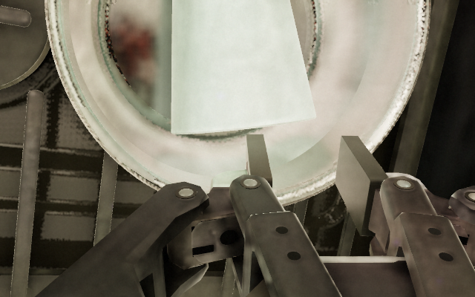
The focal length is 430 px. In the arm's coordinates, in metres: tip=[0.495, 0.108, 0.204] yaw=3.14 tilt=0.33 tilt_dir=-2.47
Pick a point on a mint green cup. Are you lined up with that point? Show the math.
Mint green cup: pixel (225, 63)
Going straight down, the gripper lands at: (215, 109)
Offset right in the picture ≈ -0.013 m, after correcting for the viewing angle (in raw pixels, the point is right of the landing spot)
Offset up in the picture ≈ 0.034 m
Picture right, in the arm's axes = (cos(yaw), sin(yaw)) = (cos(3.14), sin(3.14)) = (-1.000, 0.002)
Picture up, in the arm's axes = (-sin(yaw), cos(yaw)) = (-0.002, -1.000)
Move = offset right × picture right + offset up × picture up = -0.013 × (-1.000, 0.002) + 0.034 × (-0.002, -1.000) = (0.013, -0.034) m
New position = tip + move = (0.495, 0.108) + (0.013, -0.034) = (0.508, 0.074) m
Length of the move = √(0.013² + (-0.034)²) = 0.036 m
Lined up (within 0.02 m)? 0.036 ≥ 0.02, so no
